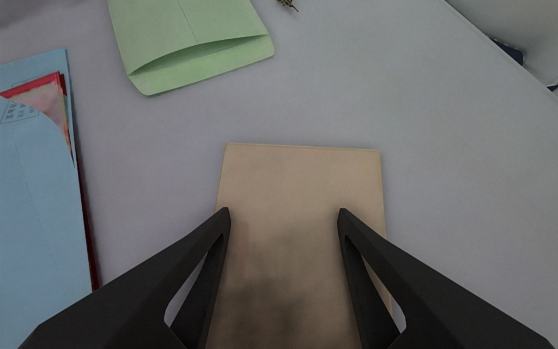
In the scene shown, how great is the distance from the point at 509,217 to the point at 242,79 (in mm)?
204

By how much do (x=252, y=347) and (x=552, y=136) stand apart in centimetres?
24.1

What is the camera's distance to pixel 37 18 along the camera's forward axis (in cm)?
17.0

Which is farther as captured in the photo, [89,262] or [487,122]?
[487,122]

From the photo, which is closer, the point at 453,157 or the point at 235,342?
the point at 235,342

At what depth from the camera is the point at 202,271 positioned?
3.67 inches

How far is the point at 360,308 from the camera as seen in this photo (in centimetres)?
8.4

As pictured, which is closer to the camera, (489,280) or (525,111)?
(489,280)

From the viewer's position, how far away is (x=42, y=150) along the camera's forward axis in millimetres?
124

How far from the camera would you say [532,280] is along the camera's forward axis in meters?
0.108

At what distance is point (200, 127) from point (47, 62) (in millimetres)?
143

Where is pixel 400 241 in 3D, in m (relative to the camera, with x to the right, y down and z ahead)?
(0.074, 0.041, 0.115)

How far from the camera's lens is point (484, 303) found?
47 mm

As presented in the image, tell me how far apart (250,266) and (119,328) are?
7.4 cm

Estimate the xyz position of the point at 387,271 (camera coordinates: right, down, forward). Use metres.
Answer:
(0.036, 0.032, 0.062)

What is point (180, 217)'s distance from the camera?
4.73 inches

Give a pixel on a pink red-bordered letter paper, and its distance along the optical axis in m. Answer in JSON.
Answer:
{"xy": [50, 87], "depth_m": 0.142}

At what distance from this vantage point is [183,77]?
146 mm
